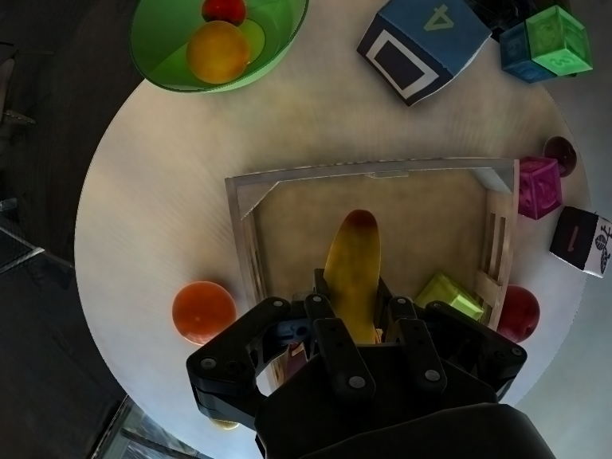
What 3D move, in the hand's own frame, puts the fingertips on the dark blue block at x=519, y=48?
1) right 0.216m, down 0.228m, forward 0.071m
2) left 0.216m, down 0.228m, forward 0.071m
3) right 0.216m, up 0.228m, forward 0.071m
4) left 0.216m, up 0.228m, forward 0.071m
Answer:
3)
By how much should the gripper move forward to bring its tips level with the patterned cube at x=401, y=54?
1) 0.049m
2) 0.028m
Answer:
1)
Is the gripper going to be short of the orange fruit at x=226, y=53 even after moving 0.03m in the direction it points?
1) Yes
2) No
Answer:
1)
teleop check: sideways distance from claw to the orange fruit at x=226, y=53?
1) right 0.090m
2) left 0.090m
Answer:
2)
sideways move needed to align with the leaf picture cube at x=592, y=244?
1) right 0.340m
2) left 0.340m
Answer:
1)
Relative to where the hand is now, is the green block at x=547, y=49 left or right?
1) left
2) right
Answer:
2)
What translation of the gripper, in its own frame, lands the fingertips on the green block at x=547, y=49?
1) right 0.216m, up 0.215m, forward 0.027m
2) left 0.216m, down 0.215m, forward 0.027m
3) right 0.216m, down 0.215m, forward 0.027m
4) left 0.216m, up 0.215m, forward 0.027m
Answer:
1)
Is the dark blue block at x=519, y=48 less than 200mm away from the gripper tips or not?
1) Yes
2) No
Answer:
2)
